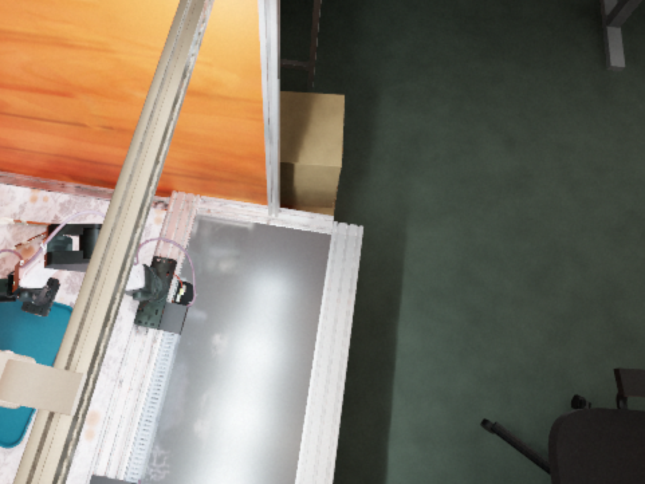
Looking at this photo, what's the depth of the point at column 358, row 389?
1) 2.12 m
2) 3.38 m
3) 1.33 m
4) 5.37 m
1
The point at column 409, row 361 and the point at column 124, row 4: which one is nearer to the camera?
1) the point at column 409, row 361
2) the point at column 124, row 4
2
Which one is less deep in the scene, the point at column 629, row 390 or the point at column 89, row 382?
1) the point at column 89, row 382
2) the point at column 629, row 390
1
